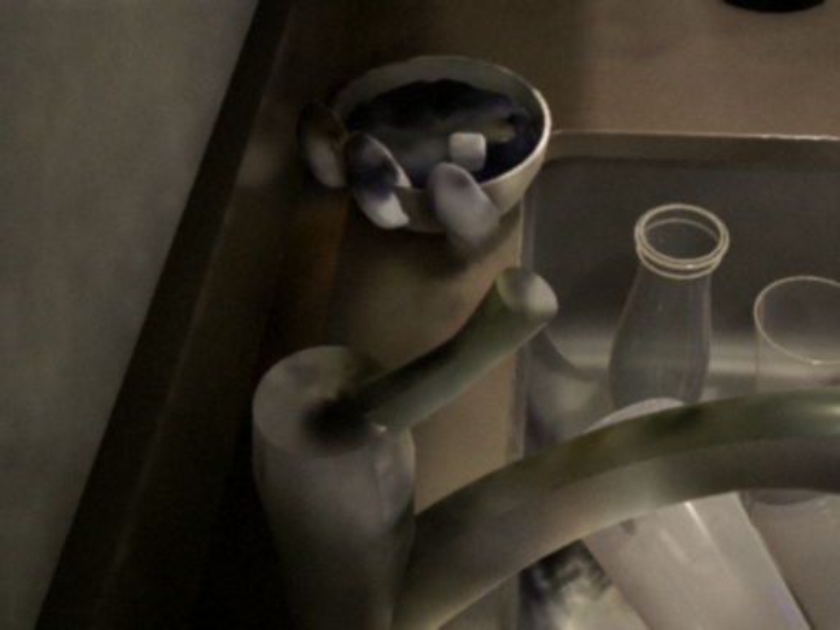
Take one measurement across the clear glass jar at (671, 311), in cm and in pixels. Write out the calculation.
Real span ~ 5.3 cm
Opposite edges: (626, 304), (710, 317)
Span in the image = sqrt((710 - 626)**2 + (317 - 304)**2) = 85 px
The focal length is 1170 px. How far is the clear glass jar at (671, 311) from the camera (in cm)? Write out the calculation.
Depth = focal length * real span / span in the image = 1170 * 5.3 / 85 = 73.0 cm
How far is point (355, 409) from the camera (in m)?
0.347
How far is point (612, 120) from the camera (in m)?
0.734
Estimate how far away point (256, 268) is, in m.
0.594
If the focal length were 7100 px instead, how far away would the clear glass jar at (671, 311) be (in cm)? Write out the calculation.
Depth = focal length * real span / span in the image = 7100 * 5.3 / 85 = 442.7 cm
